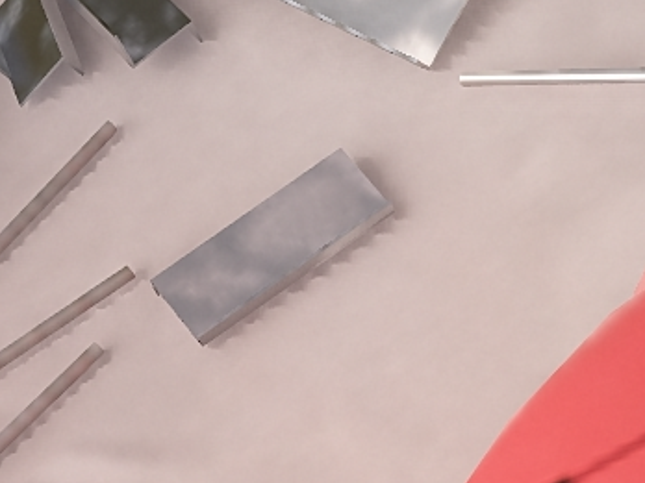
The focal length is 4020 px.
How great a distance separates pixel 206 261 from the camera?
47.6 centimetres

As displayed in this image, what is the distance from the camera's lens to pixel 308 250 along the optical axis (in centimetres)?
47.3

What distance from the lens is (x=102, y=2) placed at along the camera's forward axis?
50.7cm

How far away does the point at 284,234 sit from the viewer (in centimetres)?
47.5

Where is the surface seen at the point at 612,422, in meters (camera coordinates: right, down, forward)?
(0.026, 0.016, 0.354)

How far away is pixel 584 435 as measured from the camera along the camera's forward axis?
355 millimetres

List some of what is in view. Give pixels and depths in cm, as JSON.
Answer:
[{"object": "thin rod", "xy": [8, 230], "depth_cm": 49.2}, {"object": "small metal scrap", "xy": [112, 13], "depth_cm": 50.5}]

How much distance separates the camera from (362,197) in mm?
475

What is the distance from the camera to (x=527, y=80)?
0.479m

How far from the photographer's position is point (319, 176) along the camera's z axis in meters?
0.478
